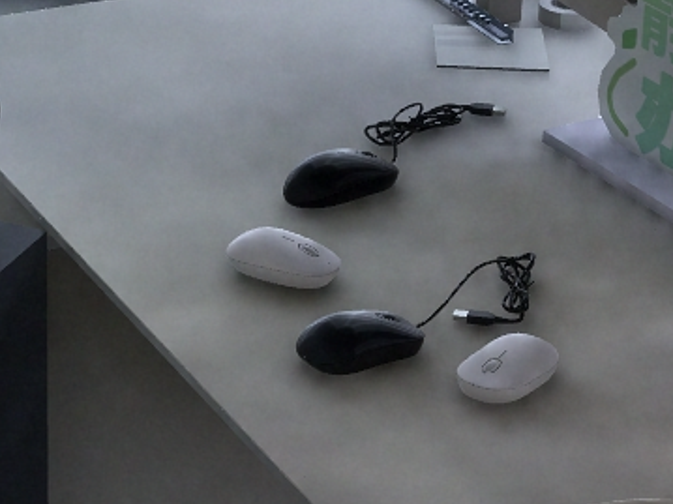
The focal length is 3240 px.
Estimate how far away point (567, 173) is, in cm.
293.5
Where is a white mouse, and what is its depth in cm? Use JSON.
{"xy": [514, 360], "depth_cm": 254.5}
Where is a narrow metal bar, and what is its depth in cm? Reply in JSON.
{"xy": [460, 2], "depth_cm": 329.5}
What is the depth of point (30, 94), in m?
3.115
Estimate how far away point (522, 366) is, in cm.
254.1
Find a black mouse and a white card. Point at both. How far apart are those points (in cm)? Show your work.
Black mouse: pixel (327, 169), depth ≈ 286.8 cm
White card: pixel (454, 44), depth ≈ 321.7 cm
Gap across the image ≈ 20.0 cm
Depth gap = 321.7 - 286.8 = 34.9 cm
Distance = sqrt(gap across the image^2 + depth gap^2) = sqrt(20.0^2 + 34.9^2) = 40.2 cm
